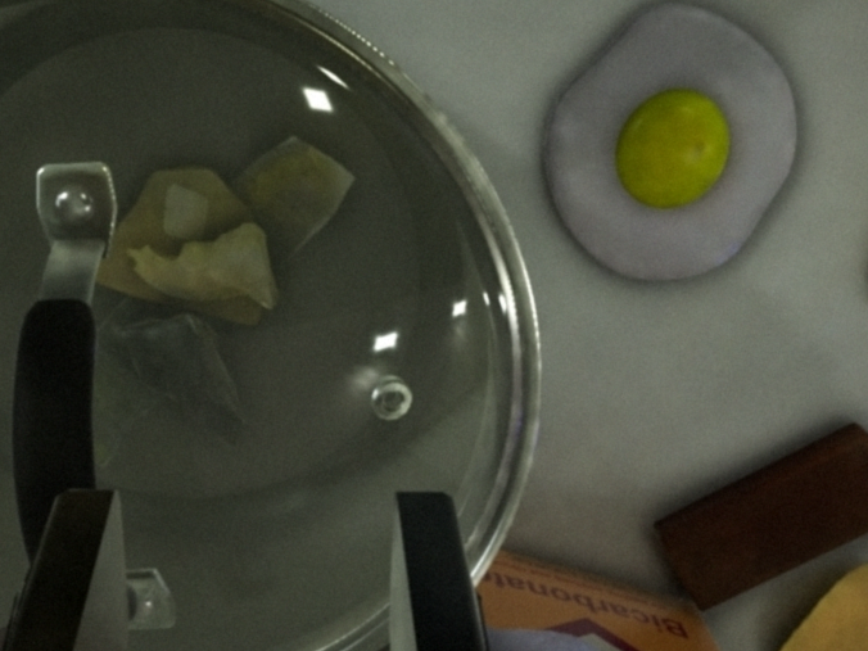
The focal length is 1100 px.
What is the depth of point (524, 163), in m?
0.304
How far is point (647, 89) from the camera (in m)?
0.289
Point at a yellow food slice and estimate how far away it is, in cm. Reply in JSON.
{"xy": [836, 628], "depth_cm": 35.1}
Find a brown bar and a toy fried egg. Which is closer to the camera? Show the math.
Brown bar: pixel (777, 515), depth ≈ 33.5 cm
Toy fried egg: pixel (711, 111), depth ≈ 28.8 cm
Compare the depths: 28.8 < 33.5
Answer: toy fried egg
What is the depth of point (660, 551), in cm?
35.3
